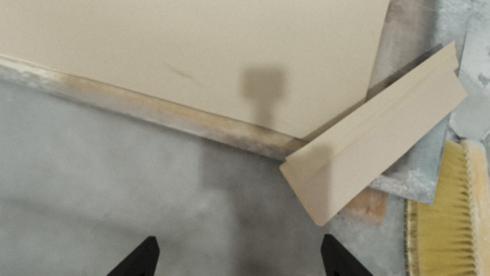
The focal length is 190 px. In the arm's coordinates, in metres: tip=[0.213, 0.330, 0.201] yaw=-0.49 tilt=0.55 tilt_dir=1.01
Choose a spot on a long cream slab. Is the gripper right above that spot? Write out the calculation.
Long cream slab: at (2, 56)
Going straight down, the gripper lands at: (237, 188)
Offset right in the picture ≈ -0.252 m
Offset up in the picture ≈ 0.150 m
Picture right, in the arm's axes = (cos(yaw), sin(yaw)) = (cos(-0.49), sin(-0.49)) = (0.882, -0.471)
Picture up, in the arm's axes = (-sin(yaw), cos(yaw)) = (0.471, 0.882)
Move = offset right · picture right + offset up · picture up = -0.252 · (0.882, -0.471) + 0.150 · (0.471, 0.882) = (-0.152, 0.251) m
Target = tip + move = (0.213, 0.330) + (-0.152, 0.251) = (0.061, 0.581) m
Distance to move = √((-0.152)² + 0.251²) = 0.293 m
Lined up (within 0.02 m)? 0.293 ≥ 0.02, so no
